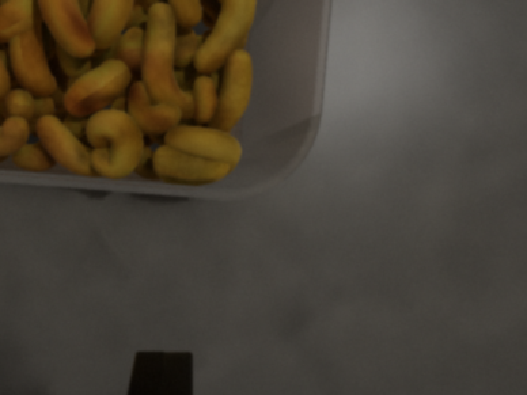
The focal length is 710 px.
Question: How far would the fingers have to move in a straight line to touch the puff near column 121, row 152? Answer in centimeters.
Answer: 14.9 cm.

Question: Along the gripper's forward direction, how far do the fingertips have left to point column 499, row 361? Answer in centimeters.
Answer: 17.8 cm.

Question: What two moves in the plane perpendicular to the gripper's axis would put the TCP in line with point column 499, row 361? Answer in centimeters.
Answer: 15.6 cm right; 5.6 cm down.

